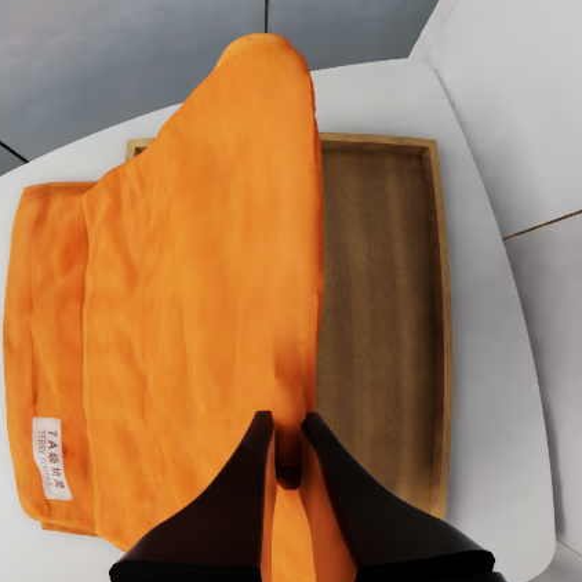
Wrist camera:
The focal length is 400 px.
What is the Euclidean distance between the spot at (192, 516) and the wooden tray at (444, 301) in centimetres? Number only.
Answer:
29.5
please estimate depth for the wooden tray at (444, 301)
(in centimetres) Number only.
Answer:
31.6
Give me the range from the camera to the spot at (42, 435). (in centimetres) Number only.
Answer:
29.6
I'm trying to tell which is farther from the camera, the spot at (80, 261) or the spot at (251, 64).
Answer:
spot at (80, 261)
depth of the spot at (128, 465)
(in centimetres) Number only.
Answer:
26.8
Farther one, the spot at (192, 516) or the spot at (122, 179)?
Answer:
spot at (122, 179)
